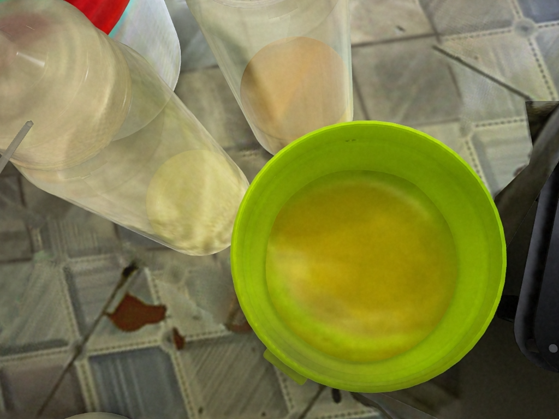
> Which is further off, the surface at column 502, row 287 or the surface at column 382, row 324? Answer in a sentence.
The surface at column 382, row 324 is the farther one.
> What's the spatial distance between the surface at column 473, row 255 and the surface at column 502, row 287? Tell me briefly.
~4.3 centimeters
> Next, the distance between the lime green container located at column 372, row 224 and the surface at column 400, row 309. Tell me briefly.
Straight line: 4.9 centimeters.
